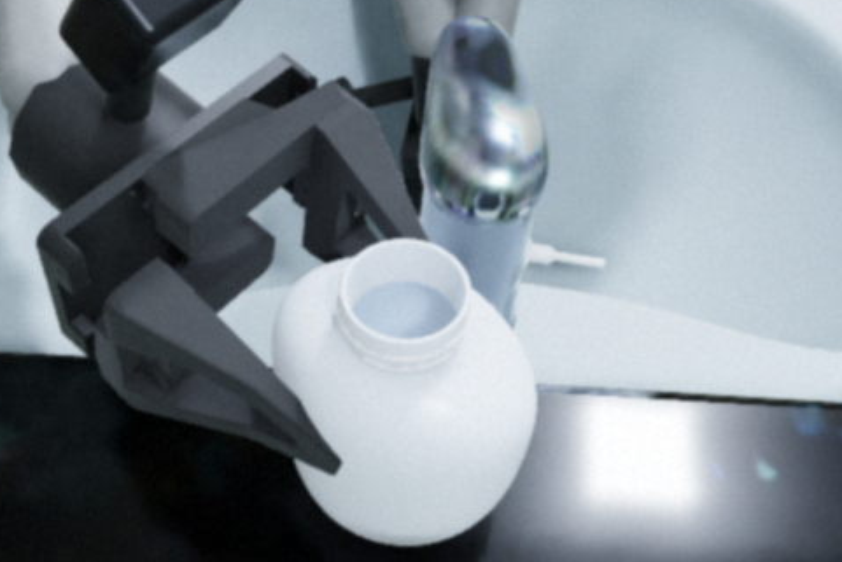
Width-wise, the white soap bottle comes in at 2.4 inches.
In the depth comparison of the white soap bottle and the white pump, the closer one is the white soap bottle.
